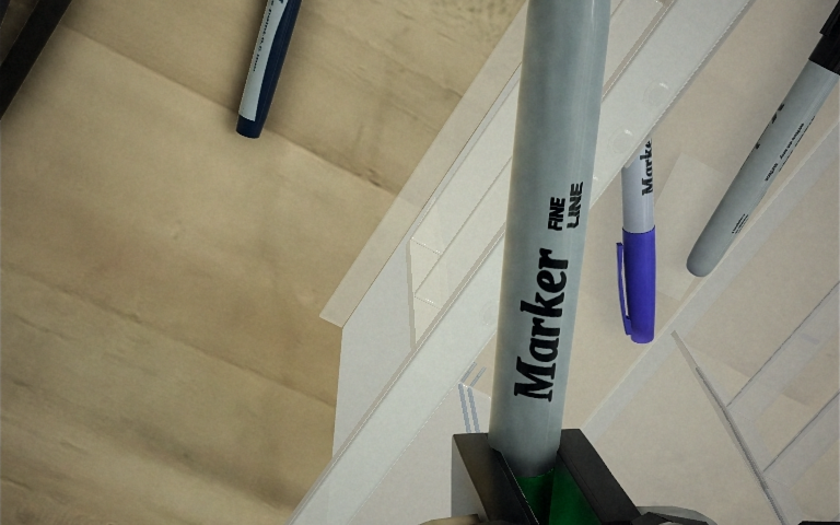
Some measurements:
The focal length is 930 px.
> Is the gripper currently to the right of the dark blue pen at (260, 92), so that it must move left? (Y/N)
Y.
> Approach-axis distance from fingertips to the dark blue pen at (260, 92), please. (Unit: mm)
159
